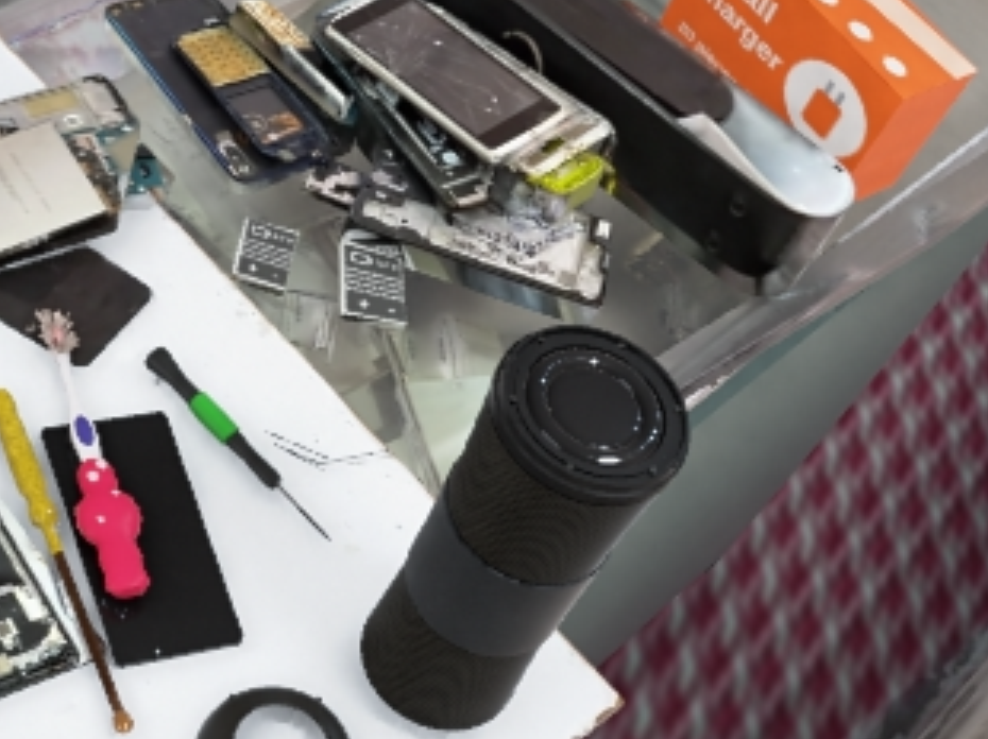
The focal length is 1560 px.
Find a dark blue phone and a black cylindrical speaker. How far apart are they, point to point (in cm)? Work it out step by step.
Dark blue phone: pixel (167, 11), depth ≈ 104.3 cm
Black cylindrical speaker: pixel (466, 584), depth ≈ 70.2 cm
Gap across the image ≈ 43.3 cm
Depth gap = 104.3 - 70.2 = 34.1 cm
Distance = √(gap across the image² + depth gap²) = √(43.3² + 34.1²) = 55.1 cm
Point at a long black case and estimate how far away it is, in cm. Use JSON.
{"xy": [664, 167], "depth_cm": 105.0}
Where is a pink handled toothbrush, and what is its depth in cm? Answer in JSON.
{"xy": [116, 511], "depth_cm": 80.6}
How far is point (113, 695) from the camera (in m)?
0.770
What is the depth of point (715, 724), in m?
2.266
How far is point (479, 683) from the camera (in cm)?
76.7
